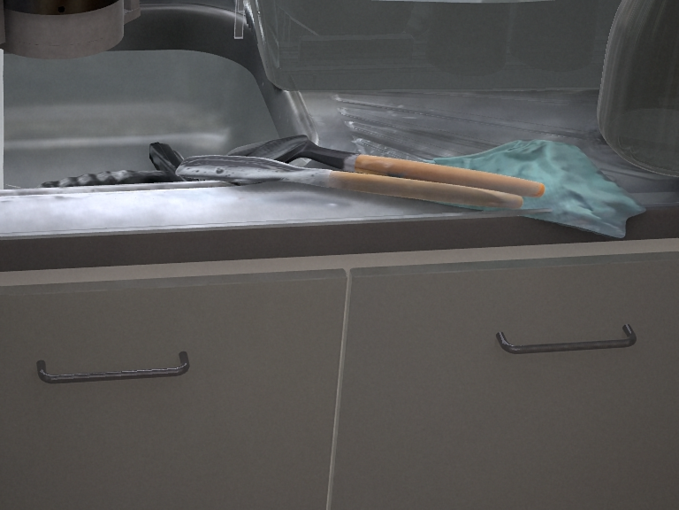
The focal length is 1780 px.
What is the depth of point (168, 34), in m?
1.824
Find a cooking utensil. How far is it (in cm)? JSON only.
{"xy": [193, 168], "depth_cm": 152.5}
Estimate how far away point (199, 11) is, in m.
1.818
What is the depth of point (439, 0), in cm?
161.0
